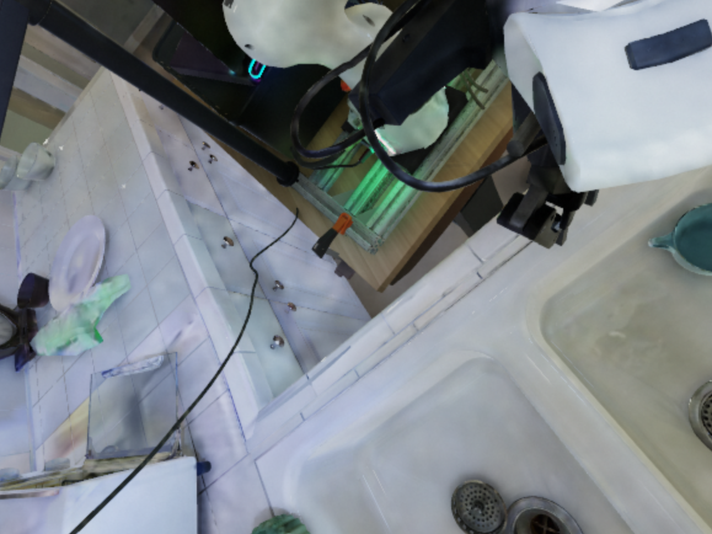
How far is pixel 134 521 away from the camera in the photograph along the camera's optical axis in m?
0.522

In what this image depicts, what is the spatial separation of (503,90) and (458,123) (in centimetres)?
11.4

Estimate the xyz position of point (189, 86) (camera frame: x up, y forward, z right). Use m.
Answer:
(0.415, 0.849, -0.380)

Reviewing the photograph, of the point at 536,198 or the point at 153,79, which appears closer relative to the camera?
the point at 536,198

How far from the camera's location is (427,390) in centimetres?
64.5

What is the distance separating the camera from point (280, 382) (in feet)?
2.438

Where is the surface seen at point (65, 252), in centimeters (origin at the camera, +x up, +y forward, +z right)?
(4.0, 103.4, -79.7)

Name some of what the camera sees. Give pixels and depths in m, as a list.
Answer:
- black cup [28, 294]: 1.058 m
- white plate [68, 267]: 1.028 m
- green cloth [58, 335]: 0.920 m
- sink strainer [482, 501]: 0.587 m

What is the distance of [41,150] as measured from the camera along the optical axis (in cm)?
120.5

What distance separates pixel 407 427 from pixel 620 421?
331mm

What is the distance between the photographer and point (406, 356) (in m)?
0.507

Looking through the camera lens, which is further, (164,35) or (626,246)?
(164,35)

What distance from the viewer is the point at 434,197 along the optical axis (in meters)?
0.711

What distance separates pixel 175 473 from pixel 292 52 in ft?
2.059

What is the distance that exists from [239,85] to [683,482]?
0.987 m

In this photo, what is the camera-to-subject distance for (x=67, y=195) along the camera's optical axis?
114.9 cm

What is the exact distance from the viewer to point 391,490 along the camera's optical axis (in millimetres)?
670
